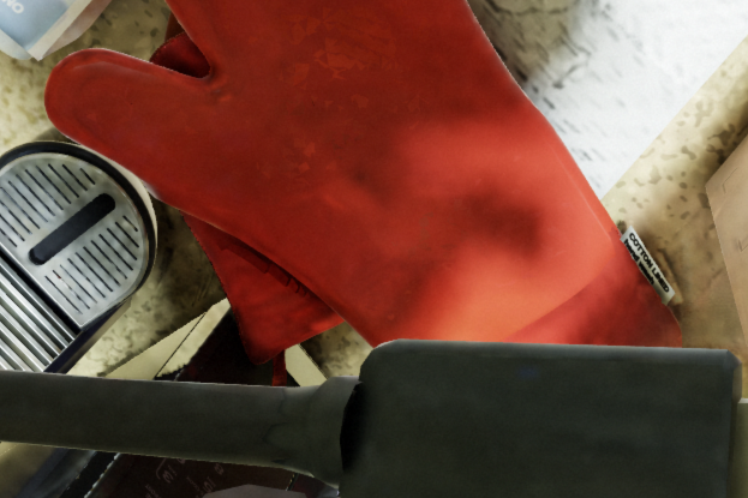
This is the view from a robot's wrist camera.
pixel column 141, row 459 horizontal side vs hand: left
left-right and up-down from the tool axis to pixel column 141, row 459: 6.6 inches to the left, then 5.3 inches down
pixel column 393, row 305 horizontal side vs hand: left
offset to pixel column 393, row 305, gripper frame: 2.7 inches to the left, then 4.1 inches down, then 13.2 inches forward
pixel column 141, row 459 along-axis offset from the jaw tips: 9.1 inches
